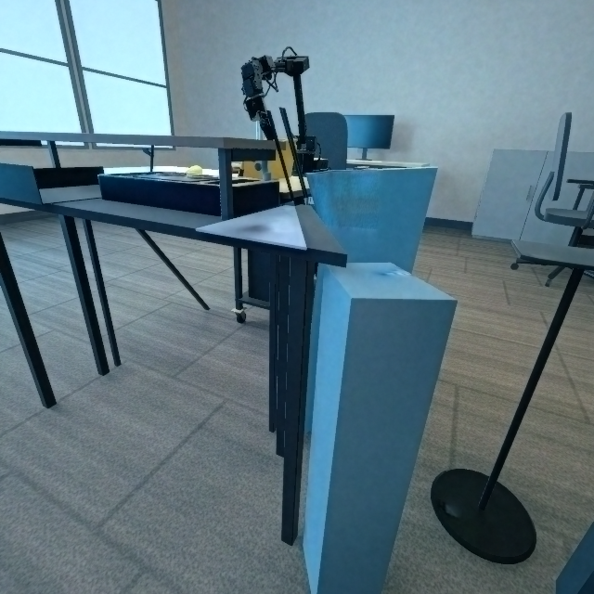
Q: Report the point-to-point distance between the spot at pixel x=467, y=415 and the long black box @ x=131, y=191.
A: 122.8 centimeters.
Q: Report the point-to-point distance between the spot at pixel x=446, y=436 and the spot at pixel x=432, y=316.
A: 87.2 centimeters.
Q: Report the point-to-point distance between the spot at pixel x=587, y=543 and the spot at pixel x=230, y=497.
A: 75.9 centimeters.
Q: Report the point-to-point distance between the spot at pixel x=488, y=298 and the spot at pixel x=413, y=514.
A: 168.5 centimeters.
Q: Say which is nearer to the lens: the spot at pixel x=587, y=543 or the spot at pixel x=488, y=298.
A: The spot at pixel x=587, y=543.
